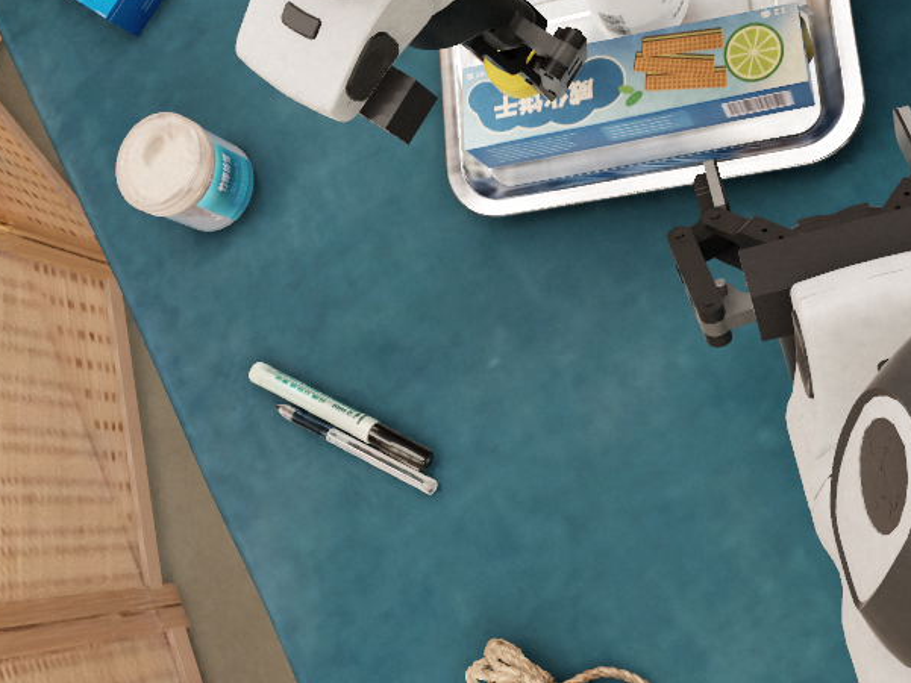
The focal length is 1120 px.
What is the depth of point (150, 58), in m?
0.895
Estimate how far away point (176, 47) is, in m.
0.886
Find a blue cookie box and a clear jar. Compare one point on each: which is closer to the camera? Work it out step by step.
Blue cookie box: at (631, 74), depth ≈ 67.6 cm
Clear jar: at (222, 193), depth ≈ 79.6 cm
Compare the depths: 67.6 < 79.6
Closer to the camera: blue cookie box
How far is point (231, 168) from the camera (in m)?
0.801
